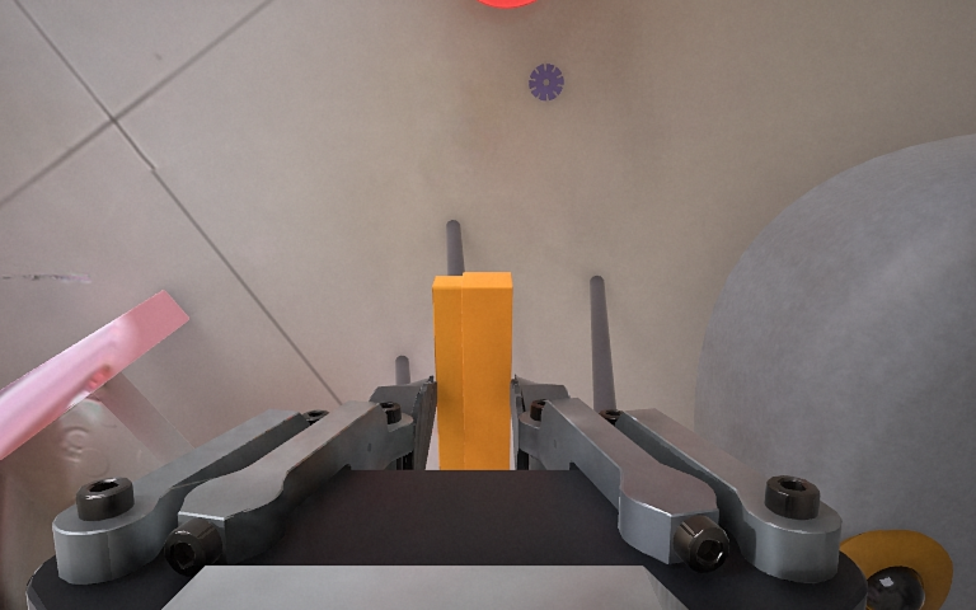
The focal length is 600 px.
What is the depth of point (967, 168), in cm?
41.0
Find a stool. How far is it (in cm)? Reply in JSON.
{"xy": [600, 337], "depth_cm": 49.2}
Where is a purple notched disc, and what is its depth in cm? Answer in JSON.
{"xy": [545, 89], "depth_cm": 56.8}
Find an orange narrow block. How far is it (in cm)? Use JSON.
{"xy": [463, 439], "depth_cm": 18.5}
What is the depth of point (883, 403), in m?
0.383
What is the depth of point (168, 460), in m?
0.507
